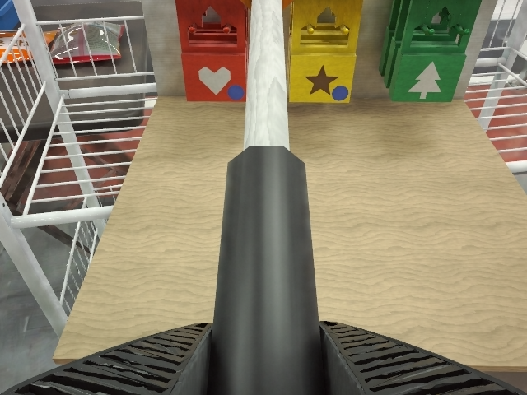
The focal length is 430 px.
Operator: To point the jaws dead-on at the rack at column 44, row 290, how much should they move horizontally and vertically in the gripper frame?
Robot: The alignment correction needed for the rack at column 44, row 290 in gripper coordinates is 24.1 cm to the left and 12.1 cm down.
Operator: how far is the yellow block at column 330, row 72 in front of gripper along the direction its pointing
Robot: 34.9 cm in the pointing direction.
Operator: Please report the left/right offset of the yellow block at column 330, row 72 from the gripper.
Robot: 6.8 cm to the right to line up with the yellow block at column 330, row 72.
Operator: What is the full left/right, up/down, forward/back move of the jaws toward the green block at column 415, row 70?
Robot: Approximately 15.4 cm to the right, 11.4 cm up and 35.0 cm forward.
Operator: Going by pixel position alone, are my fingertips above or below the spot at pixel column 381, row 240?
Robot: The fingertips appear below the spot at pixel column 381, row 240 in the 2D image.
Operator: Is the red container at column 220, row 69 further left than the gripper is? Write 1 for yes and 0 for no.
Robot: 1
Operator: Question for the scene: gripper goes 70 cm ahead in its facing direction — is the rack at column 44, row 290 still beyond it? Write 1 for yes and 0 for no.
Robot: 0
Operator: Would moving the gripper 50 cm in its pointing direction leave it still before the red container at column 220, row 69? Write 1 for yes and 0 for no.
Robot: 0
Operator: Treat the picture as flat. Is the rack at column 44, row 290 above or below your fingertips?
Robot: The rack at column 44, row 290 appears above the fingertips in the picture.
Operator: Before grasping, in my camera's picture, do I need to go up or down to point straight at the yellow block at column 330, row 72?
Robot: Up.
